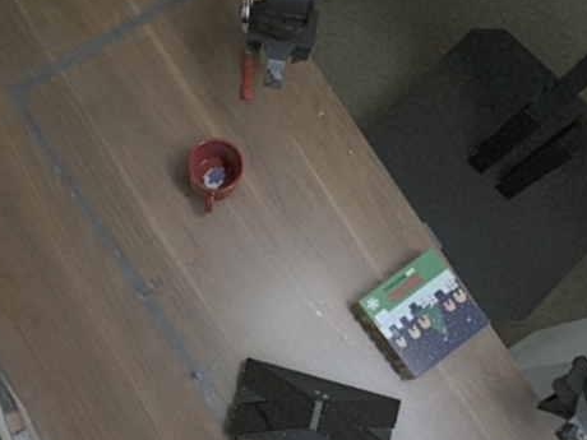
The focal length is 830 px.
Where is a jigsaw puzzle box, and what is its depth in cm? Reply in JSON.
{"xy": [425, 304], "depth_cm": 135.0}
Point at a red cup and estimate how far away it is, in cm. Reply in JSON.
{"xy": [209, 154], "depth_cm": 141.4}
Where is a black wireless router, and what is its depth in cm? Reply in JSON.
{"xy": [260, 408], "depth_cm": 133.7}
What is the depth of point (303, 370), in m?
1.38
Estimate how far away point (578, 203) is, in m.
2.10
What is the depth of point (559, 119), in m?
2.13
